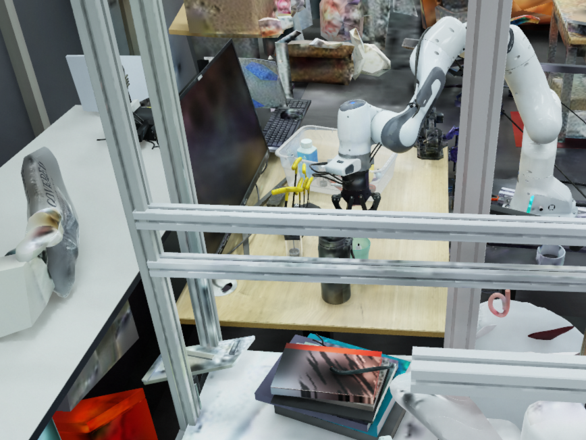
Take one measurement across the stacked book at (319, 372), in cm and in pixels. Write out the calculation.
Physical size ≈ 22.8 cm
Edge pixels: (277, 368), (378, 378)
Apparent size = √((378 − 277)² + (378 − 368)²) = 101 px
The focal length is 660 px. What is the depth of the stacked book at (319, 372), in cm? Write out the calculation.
Depth = focal length × physical size / apparent size = 660 × 22.8 / 101 = 149.0 cm
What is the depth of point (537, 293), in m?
3.089
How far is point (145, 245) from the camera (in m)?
1.260
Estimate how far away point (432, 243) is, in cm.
208.8
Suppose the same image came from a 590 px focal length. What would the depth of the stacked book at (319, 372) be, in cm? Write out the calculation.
Depth = focal length × physical size / apparent size = 590 × 22.8 / 101 = 133.2 cm
